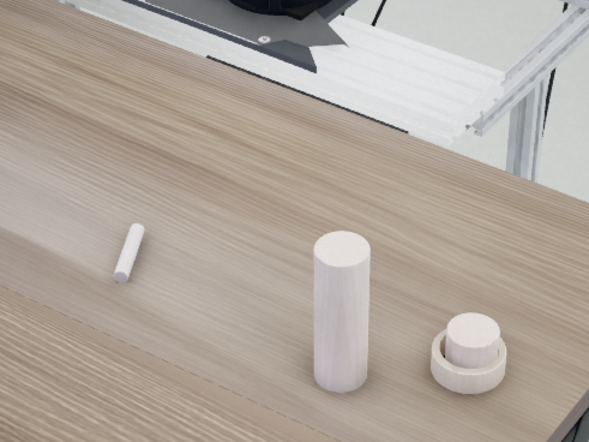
the ring seen at 484,376 / the point at 85,408 distance:
11 inches.
the point at 139,273 / the wooden cylinder seen at 466,330 distance:
8 inches.
the small thin white stick seen at 131,250 / the long cylinder seen at 344,274 distance:
7 inches.
the point at 257,5 / the point at 78,245 distance:
12 inches.
the point at 530,149 / the point at 575,412 distance:
16 inches.
the point at 575,412 depth from viewpoint:
36 inches.
the wooden cylinder seen at 466,330 z distance from camera:
36 inches.
